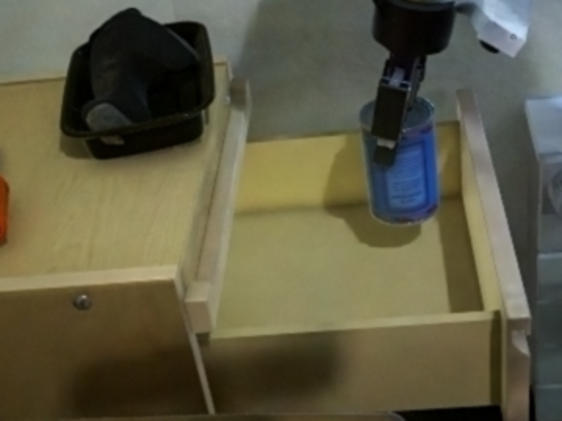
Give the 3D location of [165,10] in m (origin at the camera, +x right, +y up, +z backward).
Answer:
(-0.140, 0.242, -1.109)

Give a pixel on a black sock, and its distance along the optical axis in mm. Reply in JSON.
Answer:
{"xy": [141, 53], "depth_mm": 921}

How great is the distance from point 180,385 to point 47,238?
169mm

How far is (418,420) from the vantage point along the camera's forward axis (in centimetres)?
147.2

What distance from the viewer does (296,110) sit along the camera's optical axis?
117.0cm

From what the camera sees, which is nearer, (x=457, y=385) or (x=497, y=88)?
(x=457, y=385)

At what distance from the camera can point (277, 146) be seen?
1054 millimetres

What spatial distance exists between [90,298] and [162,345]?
2.84 inches

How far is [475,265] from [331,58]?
1.055 feet

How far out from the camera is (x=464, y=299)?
3.055 ft

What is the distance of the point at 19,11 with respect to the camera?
113.1cm

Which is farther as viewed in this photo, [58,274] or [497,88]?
[497,88]

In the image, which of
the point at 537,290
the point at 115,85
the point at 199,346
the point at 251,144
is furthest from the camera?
the point at 537,290

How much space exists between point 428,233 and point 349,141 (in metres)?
0.14

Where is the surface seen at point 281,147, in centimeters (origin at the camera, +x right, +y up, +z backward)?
(0.0, 7.2, -105.5)

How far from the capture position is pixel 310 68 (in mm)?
1133

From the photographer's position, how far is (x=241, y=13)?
110.0 centimetres

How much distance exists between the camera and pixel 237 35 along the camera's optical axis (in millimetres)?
1118
